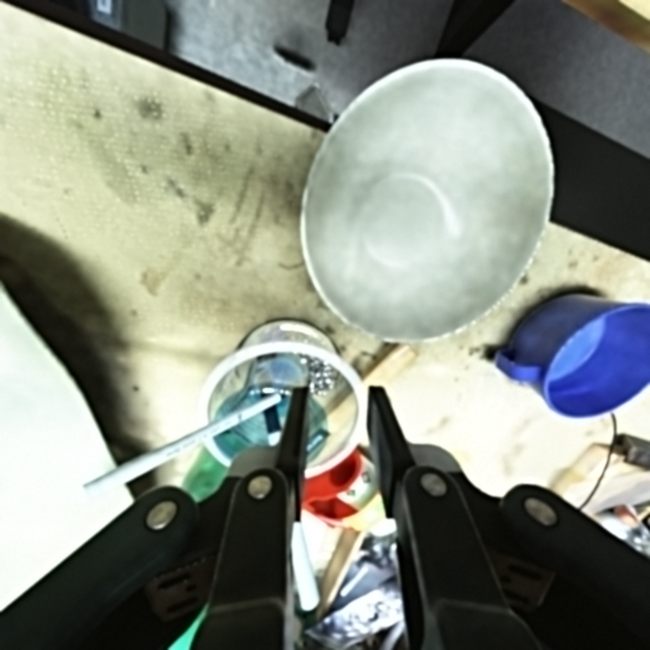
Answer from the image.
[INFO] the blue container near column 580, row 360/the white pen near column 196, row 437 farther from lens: The blue container.
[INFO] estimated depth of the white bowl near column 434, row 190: 17.3 centimeters.
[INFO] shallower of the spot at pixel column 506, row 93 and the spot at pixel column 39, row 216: The spot at pixel column 506, row 93.
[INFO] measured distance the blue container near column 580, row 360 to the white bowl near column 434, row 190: 23.3 centimeters.
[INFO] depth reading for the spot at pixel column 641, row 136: 104.1 centimeters.
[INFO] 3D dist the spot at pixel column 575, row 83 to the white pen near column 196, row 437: 162.1 centimeters.
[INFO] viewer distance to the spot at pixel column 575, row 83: 94.8 centimeters.
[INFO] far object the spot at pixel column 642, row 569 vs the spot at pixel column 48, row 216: The spot at pixel column 48, row 216.
